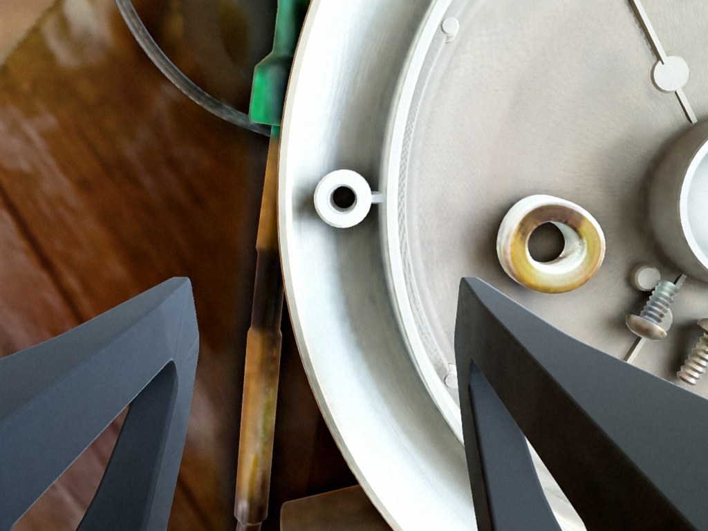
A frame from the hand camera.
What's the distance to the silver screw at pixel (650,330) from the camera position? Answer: 14.7 cm
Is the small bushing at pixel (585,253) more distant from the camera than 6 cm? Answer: Yes
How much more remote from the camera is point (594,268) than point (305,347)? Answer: 2.2 cm
